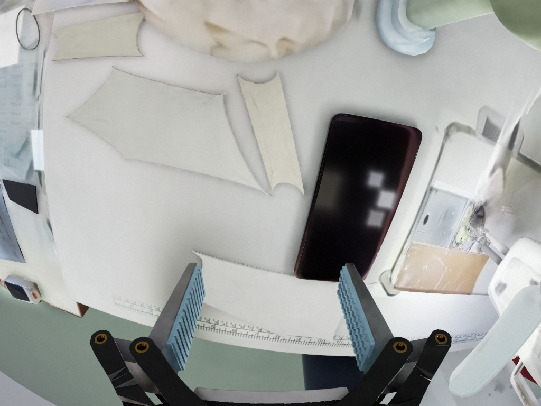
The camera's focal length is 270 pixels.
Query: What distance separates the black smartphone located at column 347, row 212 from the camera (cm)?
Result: 22.1 cm.
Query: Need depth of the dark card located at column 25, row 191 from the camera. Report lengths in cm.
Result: 23.9 cm.
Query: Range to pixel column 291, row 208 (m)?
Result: 0.231 m.
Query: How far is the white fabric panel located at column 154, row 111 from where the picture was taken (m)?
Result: 0.196 m.
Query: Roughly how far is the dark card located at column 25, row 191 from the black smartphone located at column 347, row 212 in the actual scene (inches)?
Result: 14.4 in.
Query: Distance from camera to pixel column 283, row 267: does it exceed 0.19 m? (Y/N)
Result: Y.
